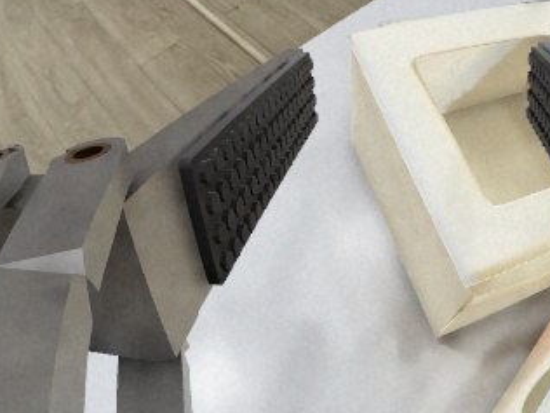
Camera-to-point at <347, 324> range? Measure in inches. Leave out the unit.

10.2

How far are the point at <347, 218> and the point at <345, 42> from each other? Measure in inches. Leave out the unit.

5.4

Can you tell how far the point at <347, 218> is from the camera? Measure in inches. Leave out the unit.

11.3

